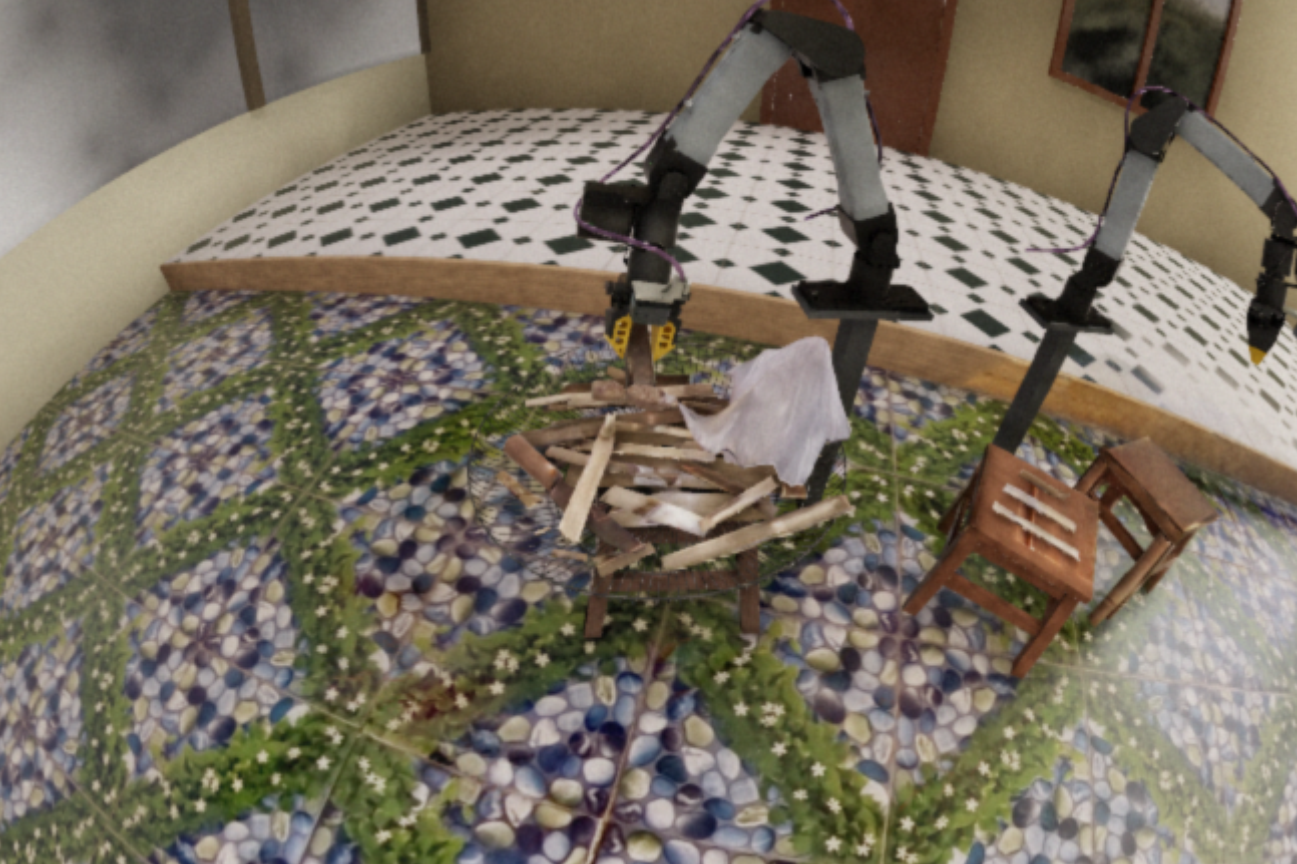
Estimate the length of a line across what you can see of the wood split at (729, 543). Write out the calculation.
Physical size ≈ 23.6 cm
Edge pixels: (663, 567), (847, 503)
Size in pixels = √((847 − 663)² + (567 − 503)²) = 195 px
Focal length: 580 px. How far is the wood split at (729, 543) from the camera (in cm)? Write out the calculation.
Depth = focal length × physical size ÷ size in pixels = 580 × 23.6 ÷ 195 = 70.2 cm
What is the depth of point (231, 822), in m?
0.655
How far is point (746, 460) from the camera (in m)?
0.728
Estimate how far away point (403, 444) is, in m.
1.223
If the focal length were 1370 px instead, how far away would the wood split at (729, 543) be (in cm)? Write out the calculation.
Depth = focal length × physical size ÷ size in pixels = 1370 × 23.6 ÷ 195 = 165.8 cm
